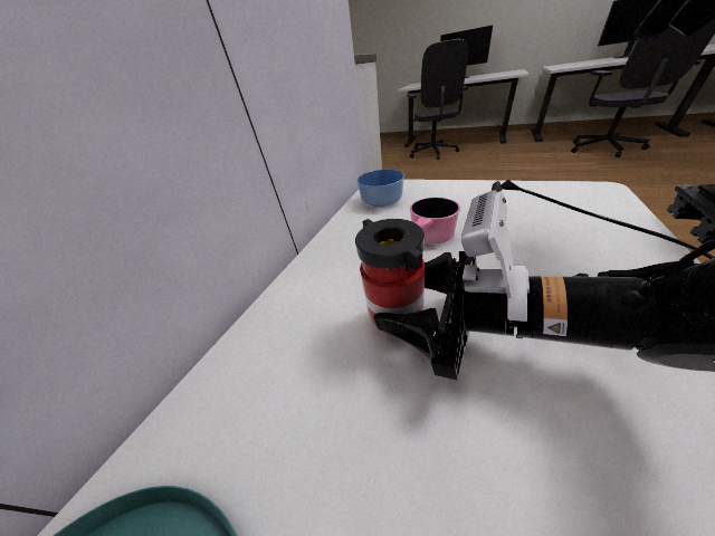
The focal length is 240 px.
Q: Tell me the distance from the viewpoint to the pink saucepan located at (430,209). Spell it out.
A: four hundred eighty-four millimetres
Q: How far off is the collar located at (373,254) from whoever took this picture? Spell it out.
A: two hundred twenty-two millimetres
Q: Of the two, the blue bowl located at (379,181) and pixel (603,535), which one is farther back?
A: the blue bowl located at (379,181)
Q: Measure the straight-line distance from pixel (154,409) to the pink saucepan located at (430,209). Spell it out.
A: five hundred eight millimetres
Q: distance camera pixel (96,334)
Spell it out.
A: two hundred twenty-eight millimetres
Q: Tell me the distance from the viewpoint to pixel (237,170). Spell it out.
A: three hundred forty-one millimetres
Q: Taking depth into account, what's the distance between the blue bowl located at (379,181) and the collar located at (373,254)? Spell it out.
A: four hundred seventy-four millimetres
